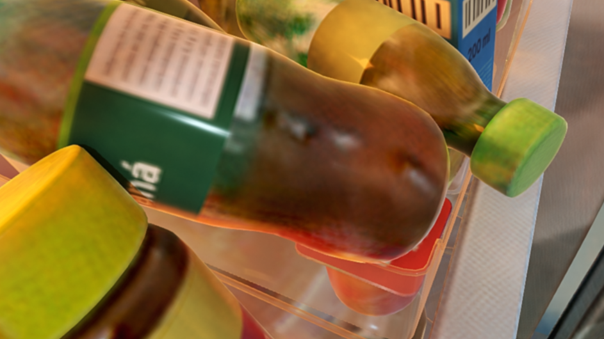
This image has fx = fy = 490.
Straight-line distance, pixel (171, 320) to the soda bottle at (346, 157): 5.5 cm.
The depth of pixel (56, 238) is 8.5 cm.
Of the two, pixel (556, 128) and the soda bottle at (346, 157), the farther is pixel (556, 128).
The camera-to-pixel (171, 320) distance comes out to 9.7 cm.
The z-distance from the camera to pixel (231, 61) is 11.8 cm.
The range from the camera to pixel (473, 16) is 20.3 cm.
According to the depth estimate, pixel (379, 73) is 17.6 cm from the camera.
